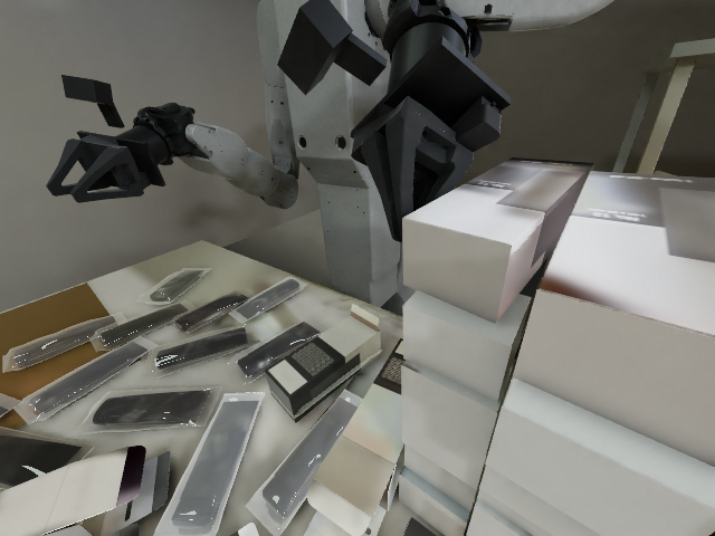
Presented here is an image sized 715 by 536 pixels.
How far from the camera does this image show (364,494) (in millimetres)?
254

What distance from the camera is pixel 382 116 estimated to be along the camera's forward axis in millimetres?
209

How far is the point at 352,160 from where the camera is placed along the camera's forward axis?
0.622m

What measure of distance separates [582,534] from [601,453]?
0.266 feet

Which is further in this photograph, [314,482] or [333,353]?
[333,353]

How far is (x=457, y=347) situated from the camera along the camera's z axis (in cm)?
16.8

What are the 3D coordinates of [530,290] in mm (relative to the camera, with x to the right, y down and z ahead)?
(108, 14, 180)

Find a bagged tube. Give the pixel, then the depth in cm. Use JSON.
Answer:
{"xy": [168, 356], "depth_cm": 45.3}

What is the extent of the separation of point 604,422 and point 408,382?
11.4cm

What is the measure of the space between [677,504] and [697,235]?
0.103 meters

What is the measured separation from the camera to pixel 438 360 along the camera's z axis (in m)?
0.184

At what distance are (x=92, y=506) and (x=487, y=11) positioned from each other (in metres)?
0.546

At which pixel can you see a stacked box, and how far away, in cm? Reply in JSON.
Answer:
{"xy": [440, 346], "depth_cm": 17.7}

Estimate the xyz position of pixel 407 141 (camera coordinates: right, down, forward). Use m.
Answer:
(0.031, -0.080, 0.180)

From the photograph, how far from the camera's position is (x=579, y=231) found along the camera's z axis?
13.4 centimetres

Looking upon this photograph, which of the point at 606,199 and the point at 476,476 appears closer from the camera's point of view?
the point at 606,199

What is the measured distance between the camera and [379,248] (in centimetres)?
79.8

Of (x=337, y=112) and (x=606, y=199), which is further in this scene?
(x=337, y=112)

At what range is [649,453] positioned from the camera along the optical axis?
0.324 feet
